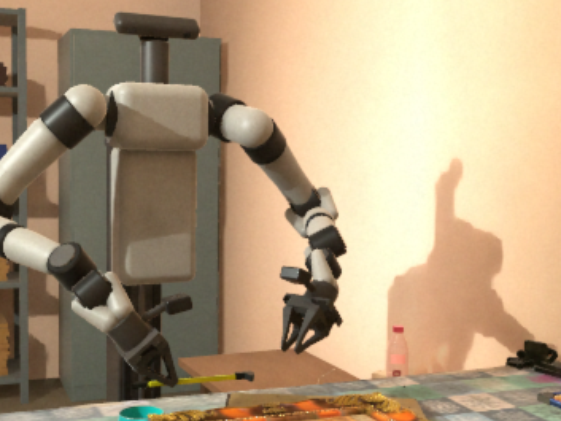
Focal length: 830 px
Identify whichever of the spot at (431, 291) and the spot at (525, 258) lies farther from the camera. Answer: spot at (431, 291)
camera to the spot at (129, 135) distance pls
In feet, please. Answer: 5.4
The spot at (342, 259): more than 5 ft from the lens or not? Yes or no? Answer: Yes.
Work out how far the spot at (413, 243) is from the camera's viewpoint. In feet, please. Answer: 8.5
